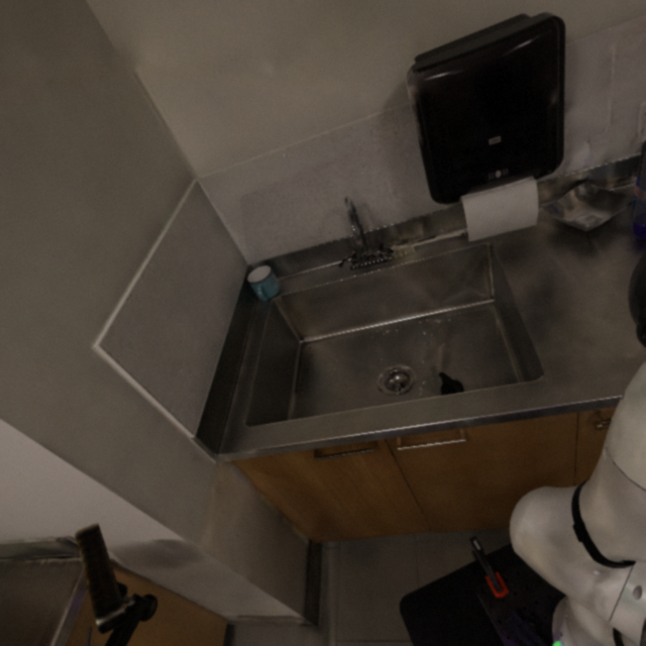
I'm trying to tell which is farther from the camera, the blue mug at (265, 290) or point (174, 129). The blue mug at (265, 290)
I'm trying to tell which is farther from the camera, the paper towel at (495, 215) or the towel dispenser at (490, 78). The paper towel
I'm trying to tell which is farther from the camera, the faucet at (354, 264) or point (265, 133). The faucet at (354, 264)
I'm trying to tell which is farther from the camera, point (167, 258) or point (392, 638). Point (392, 638)
